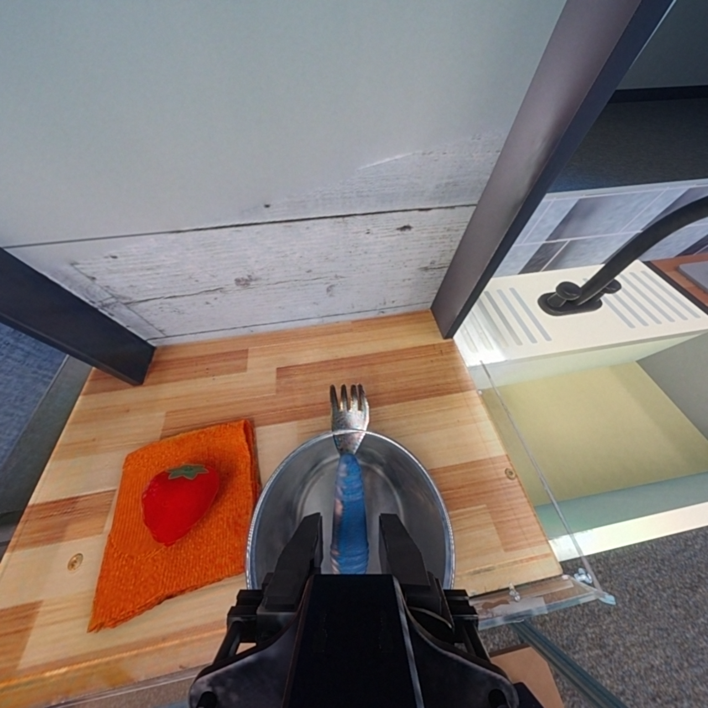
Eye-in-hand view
Input: The fork at (x=348, y=545) and the spot at (x=609, y=645): distance? Reply in plain English.
Output: About 85 centimetres, straight-line.
Input: How far away does the red strawberry at (x=181, y=490) sit from the point where this was shot? Reply in plain English.
Output: Its depth is about 13 centimetres.
Input: Is the camera more than 2.8 centimetres away from the spot at (x=361, y=696)? (yes/no)
Output: Yes.
Input: Estimate how far from the lens the fork at (x=348, y=545) is. Reply in plain English.
Output: Roughly 13 centimetres from the viewpoint.
Input: Is the spot at (x=202, y=515) less than 6.8 centimetres out from the lens? (yes/no)
Output: No.
Input: How far apart, point to point, are the spot at (x=40, y=337) and the red strawberry at (x=181, y=490)? Reply in plain English.
Output: My estimate is 15 centimetres.
Input: I want to know how far the spot at (x=40, y=337) is from the camera. Reply in plain English.
Output: Around 15 centimetres.
